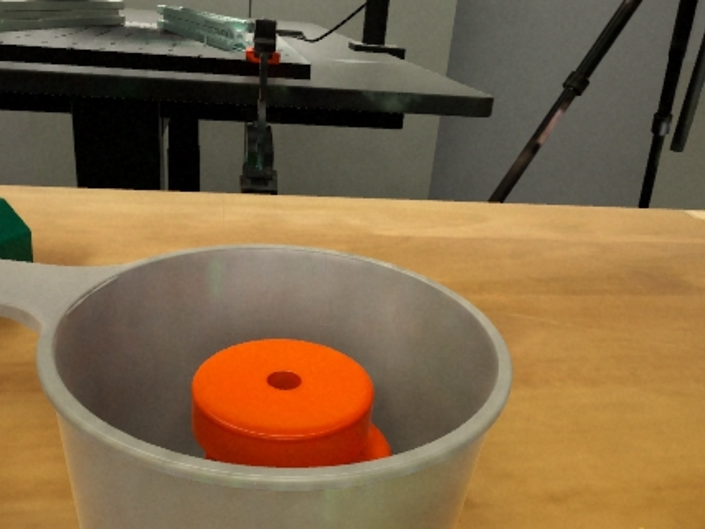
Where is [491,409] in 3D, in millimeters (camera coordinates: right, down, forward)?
(22, 23, 105)

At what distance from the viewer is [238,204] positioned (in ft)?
1.269

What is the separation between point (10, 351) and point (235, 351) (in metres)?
0.113

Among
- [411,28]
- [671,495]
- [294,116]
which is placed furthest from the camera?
[411,28]

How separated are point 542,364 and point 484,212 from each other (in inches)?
7.60

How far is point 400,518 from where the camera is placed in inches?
3.85

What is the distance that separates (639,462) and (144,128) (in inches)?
17.90

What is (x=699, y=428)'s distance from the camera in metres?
0.213

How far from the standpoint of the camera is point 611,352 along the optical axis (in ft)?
0.841

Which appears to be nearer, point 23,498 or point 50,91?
point 23,498

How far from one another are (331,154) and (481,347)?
6.238ft

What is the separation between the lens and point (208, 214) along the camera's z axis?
0.365 m

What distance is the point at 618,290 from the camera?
318 millimetres

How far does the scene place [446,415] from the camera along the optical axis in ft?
0.477

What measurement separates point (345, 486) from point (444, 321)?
6.6 cm

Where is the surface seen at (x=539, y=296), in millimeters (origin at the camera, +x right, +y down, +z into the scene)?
(86, 15, 301)

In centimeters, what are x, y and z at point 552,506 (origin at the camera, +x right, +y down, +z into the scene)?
(5.3, 6.4, 17.2)

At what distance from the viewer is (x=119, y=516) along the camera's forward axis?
9.7 cm

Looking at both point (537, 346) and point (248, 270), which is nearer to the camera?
point (248, 270)

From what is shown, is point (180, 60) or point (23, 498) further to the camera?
point (180, 60)

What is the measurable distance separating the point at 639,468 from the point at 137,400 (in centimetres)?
14.2

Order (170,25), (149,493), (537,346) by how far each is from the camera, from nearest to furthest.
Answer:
(149,493)
(537,346)
(170,25)

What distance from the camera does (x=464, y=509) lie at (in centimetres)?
16.7
